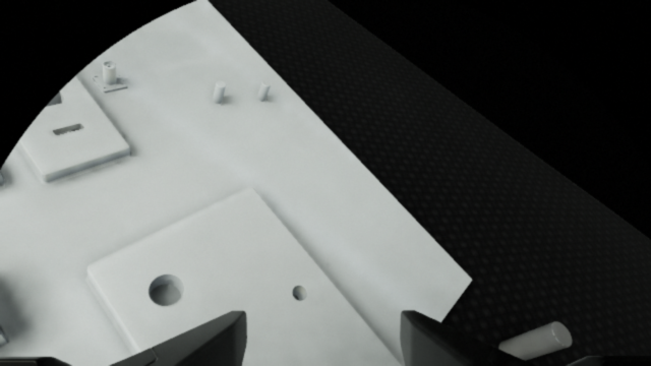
**Let me know the depth of the grey peg at (547,338). (Unit: cm) Roughly is fine.**
25 cm

**Give the depth of pixel (342,210) relative to the camera. (Unit: cm) Roughly is fine.**
29 cm

**Pixel (115,339) — depth, in cm? Roughly is fine.**
19 cm

**Which one's nearer, pixel (467,191) or pixel (393,267)?**
pixel (393,267)

**From where the camera sits, does pixel (420,106) lie nearer than pixel (265,297)? Answer yes or no.**
no

**At what distance from the camera does pixel (406,291) appear, in cm? Roughly is fine.**
27 cm

